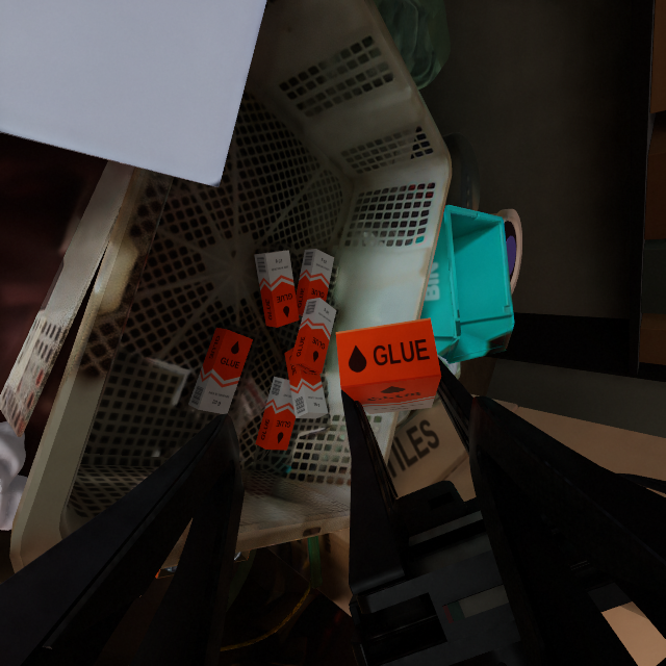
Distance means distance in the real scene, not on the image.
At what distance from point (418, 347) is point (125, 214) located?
17.4cm

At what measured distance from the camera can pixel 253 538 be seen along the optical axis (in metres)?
0.288

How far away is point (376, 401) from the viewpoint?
6.86 inches

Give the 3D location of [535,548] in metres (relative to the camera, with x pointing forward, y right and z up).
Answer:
(0.078, 0.044, -0.047)

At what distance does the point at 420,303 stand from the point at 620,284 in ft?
4.267

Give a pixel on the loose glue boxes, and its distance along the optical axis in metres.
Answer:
[276,261], 0.443 metres

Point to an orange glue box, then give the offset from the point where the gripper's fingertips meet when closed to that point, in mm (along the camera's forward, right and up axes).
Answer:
(413, 377), offset (35, 25, 9)

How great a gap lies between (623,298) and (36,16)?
1.771 meters

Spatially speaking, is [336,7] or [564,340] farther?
[564,340]

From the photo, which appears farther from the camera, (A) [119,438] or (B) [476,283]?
(B) [476,283]

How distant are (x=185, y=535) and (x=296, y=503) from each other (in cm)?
15.1

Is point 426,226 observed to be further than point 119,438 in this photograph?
Yes

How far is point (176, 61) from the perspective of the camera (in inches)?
5.90

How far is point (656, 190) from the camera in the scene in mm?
774

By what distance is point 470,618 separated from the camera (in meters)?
0.115

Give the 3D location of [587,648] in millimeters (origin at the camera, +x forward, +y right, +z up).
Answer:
(67, 48, -59)

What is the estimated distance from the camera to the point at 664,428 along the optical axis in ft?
4.666

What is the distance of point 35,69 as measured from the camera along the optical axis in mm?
125

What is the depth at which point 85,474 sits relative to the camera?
30.9 cm
